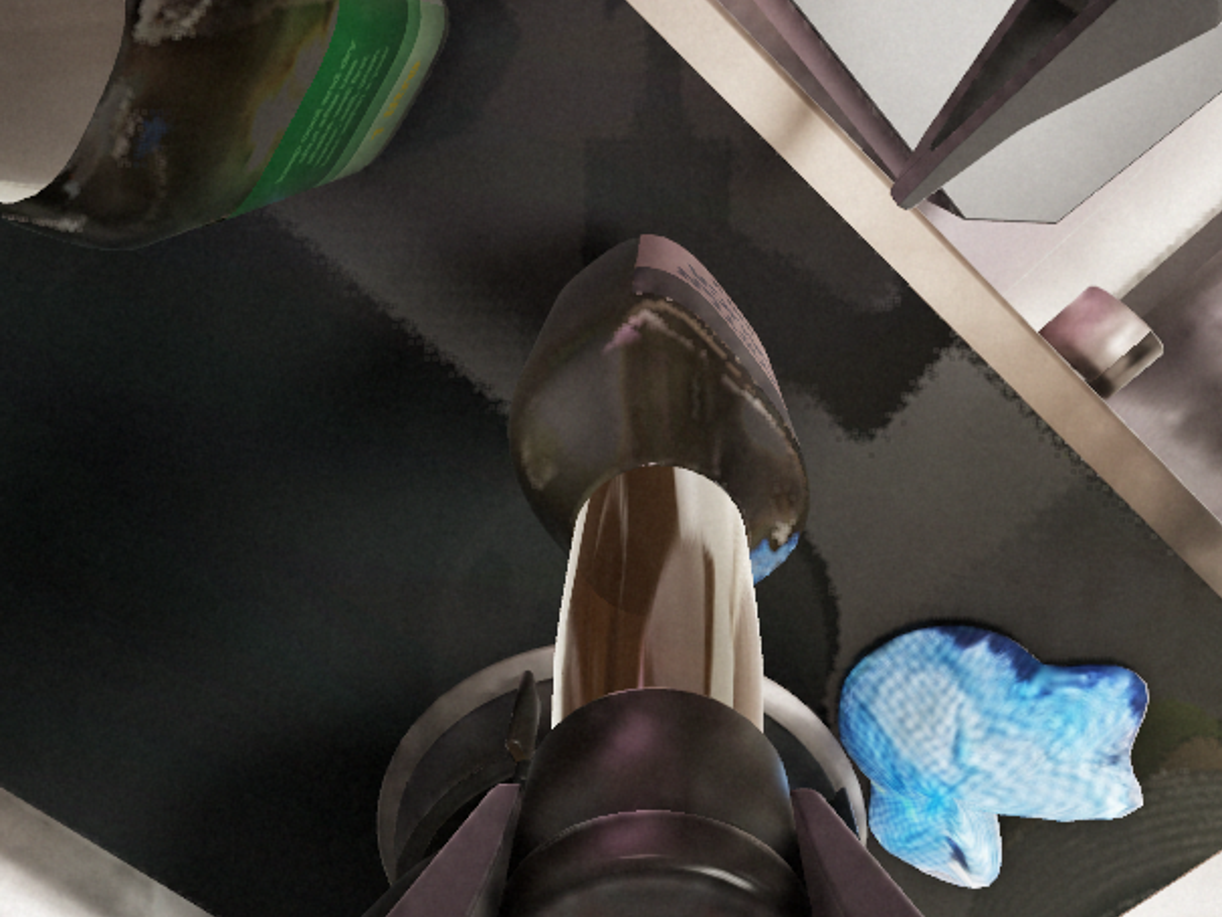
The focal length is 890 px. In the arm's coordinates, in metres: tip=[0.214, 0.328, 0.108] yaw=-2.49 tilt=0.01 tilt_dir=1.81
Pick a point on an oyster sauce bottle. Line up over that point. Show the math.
Oyster sauce bottle: at (683, 451)
Where the gripper would land: (656, 551)
Gap right in the picture: about 0.005 m
Gap up in the picture: about 0.018 m
Picture right, in the arm's axes = (cos(yaw), sin(yaw)) = (cos(-2.49), sin(-2.49)) = (-0.795, -0.606)
Picture up, in the arm's axes = (-sin(yaw), cos(yaw)) = (0.606, -0.795)
Move = gap right * picture right + gap up * picture up = 0.005 * (-0.795, -0.606) + 0.018 * (0.606, -0.795) = (0.007, -0.017) m
Goal = tip + move = (0.214, 0.328) + (0.007, -0.017) = (0.221, 0.311) m
Length of the move = sqrt(0.007^2 + (-0.017)^2) = 0.018 m
Already lined up (within 0.02 m)? 0.018 < 0.02, so yes
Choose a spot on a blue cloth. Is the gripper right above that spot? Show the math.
Blue cloth: at (928, 718)
Where the gripper would land: (656, 551)
Gap right in the picture: about 0.114 m
Gap up in the picture: about -0.167 m
Picture right, in the arm's axes = (cos(yaw), sin(yaw)) = (cos(-2.49), sin(-2.49)) = (-0.795, -0.606)
Picture up, in the arm's axes = (-sin(yaw), cos(yaw)) = (0.606, -0.795)
Move = gap right * picture right + gap up * picture up = 0.114 * (-0.795, -0.606) + (-0.167) * (0.606, -0.795) = (-0.192, 0.064) m
Goal = tip + move = (0.214, 0.328) + (-0.192, 0.064) = (0.022, 0.392) m
Length of the move = sqrt((-0.192)^2 + 0.064^2) = 0.202 m
Lined up (within 0.02 m)? 0.202 >= 0.02, so no
